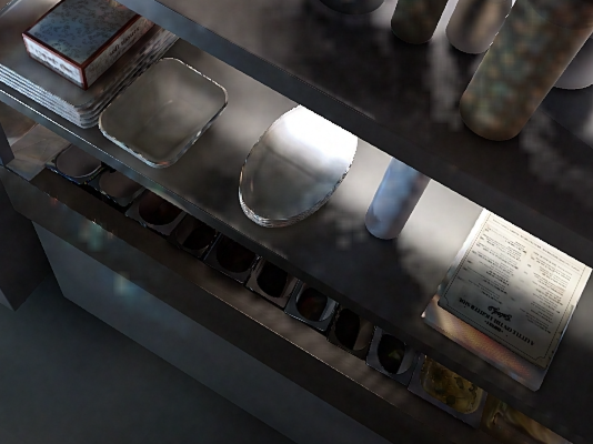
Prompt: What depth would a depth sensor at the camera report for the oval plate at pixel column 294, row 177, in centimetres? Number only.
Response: 111

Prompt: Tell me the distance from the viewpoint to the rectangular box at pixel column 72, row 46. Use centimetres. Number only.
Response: 107

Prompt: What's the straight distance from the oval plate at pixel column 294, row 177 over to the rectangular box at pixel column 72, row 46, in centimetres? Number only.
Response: 40

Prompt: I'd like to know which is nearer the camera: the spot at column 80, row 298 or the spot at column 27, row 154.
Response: spot at column 27, row 154

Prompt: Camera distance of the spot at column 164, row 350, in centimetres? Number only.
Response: 194

